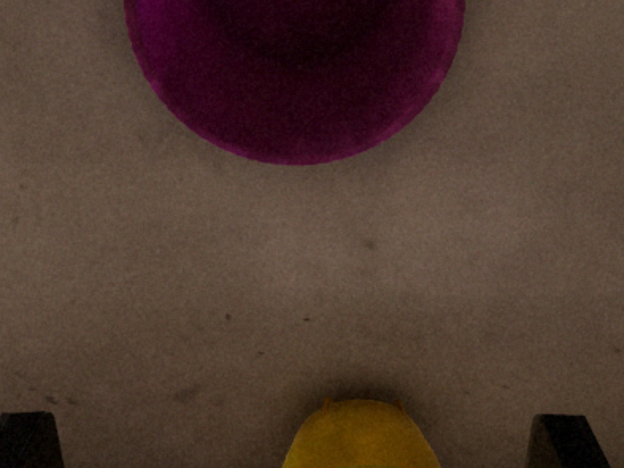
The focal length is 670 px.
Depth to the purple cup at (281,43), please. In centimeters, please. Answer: around 15.1 cm
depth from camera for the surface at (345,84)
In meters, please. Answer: around 0.145 m
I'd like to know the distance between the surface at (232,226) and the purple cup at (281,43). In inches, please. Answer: around 2.3 in
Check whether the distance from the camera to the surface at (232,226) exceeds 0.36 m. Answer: no
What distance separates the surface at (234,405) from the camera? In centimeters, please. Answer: around 23.6 cm
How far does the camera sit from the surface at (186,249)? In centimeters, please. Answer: around 19.3 cm
